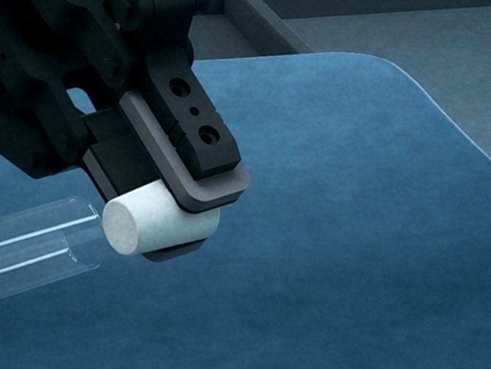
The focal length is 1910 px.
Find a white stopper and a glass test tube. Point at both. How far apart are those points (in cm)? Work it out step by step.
White stopper: pixel (146, 217), depth ≈ 50.4 cm
Glass test tube: pixel (18, 241), depth ≈ 47.5 cm
Offset in the image plane ≈ 3.1 cm
Depth offset = 50.4 - 47.5 = 2.9 cm
Straight-line distance = √(offset in the image plane² + depth offset²) = √(3.1² + 2.9²) = 4.2 cm
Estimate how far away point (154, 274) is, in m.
0.86
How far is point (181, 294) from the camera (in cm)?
83.7
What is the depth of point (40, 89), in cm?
54.3
